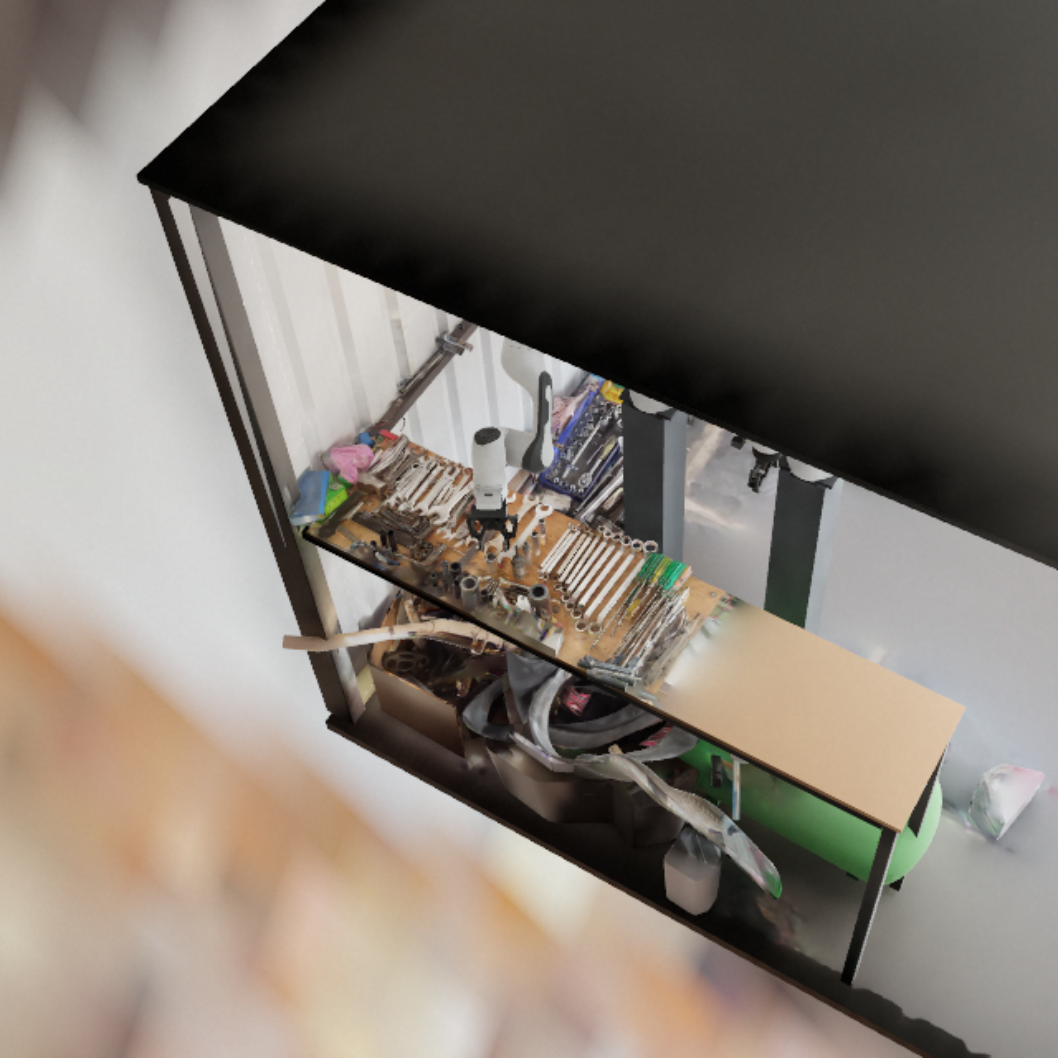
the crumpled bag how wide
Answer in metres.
0.15
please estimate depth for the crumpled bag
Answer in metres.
4.66
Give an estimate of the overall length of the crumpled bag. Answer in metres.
0.23
